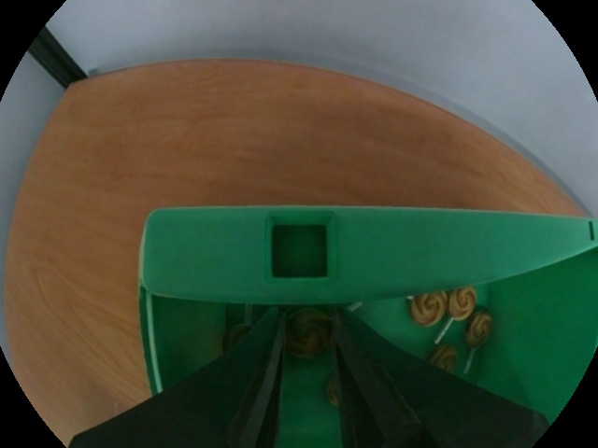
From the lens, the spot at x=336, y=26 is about 11.8 cm away.
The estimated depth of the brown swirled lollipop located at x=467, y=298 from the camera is 8.6 cm.
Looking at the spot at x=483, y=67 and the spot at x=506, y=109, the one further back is the spot at x=506, y=109.
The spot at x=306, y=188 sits 10.6 cm from the camera.
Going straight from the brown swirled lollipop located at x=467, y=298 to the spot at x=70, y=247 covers 24.3 cm.
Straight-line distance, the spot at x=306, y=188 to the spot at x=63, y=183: 19.1 cm.
